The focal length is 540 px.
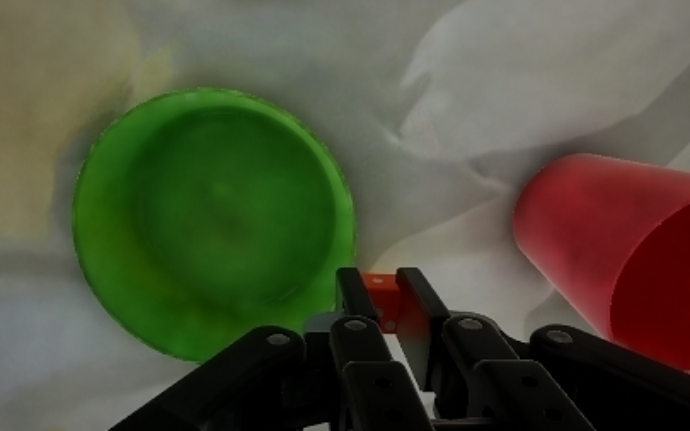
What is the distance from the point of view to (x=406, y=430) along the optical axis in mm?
83

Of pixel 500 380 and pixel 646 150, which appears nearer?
pixel 500 380

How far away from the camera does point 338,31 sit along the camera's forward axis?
24.1 centimetres

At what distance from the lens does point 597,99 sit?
269 mm

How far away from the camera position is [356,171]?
0.833ft

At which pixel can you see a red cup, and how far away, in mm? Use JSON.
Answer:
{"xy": [617, 258], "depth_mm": 195}

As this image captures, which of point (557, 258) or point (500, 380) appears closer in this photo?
point (500, 380)

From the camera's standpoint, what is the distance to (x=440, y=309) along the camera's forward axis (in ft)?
0.461

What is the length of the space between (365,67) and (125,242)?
14.0 centimetres

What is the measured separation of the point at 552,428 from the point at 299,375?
50 mm

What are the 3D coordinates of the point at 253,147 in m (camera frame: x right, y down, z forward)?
(-0.045, -0.032, 0.256)

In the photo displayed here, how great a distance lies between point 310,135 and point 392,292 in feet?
0.251

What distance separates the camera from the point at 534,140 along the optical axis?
272 millimetres

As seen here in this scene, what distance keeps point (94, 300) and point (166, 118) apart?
101mm

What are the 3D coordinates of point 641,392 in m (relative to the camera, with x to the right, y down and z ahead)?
(0.057, 0.035, 0.110)

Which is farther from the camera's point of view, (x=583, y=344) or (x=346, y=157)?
(x=346, y=157)

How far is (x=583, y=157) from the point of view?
0.259 m

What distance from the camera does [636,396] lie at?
0.110 meters
